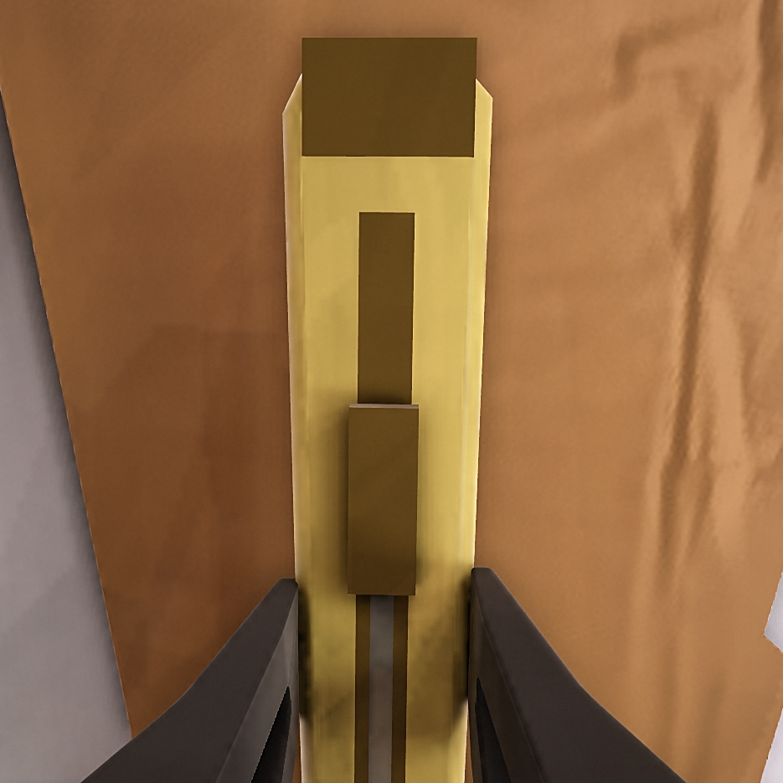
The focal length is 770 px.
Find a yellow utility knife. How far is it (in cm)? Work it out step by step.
Position in the image: (376, 369)
Edge pixels: (290, 410), (479, 410)
Size in pixels = 479 - 290 = 189 px
True size ≈ 2.6 cm
Depth = focal length × true size / size in pixels = 770 × 2.6 / 189 = 10.6 cm
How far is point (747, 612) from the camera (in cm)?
13.9
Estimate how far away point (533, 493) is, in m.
0.136
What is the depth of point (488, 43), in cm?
12.8
